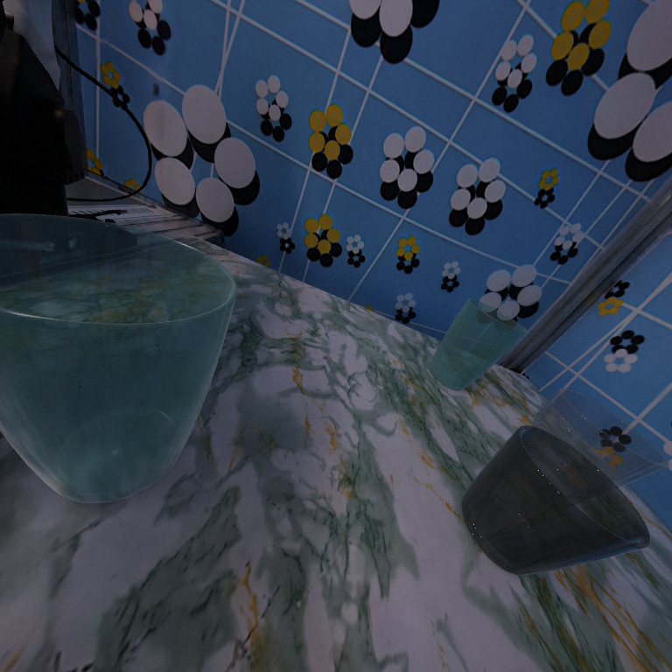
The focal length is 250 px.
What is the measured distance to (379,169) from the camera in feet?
1.482

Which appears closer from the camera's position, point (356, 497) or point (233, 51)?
point (356, 497)

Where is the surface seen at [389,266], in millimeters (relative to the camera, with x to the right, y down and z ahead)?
(114, -148, 532)

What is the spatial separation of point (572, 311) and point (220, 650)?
705mm

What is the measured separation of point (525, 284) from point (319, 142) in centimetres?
49.5

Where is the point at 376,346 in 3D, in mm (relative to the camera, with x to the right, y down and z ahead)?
(61, 15, 375)

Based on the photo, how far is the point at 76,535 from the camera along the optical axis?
110mm

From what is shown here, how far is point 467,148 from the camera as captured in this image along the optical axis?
42.7cm

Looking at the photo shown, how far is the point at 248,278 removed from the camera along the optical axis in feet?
1.283

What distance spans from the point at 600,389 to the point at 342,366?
0.481 m

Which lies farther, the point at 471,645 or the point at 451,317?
the point at 451,317

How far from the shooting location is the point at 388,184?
461mm

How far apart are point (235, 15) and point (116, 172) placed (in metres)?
0.342

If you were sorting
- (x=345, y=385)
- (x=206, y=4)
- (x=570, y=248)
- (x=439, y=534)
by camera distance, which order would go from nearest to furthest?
1. (x=439, y=534)
2. (x=345, y=385)
3. (x=206, y=4)
4. (x=570, y=248)

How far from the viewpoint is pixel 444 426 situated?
0.915ft

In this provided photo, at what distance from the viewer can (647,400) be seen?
379mm

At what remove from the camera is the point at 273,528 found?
0.140 m
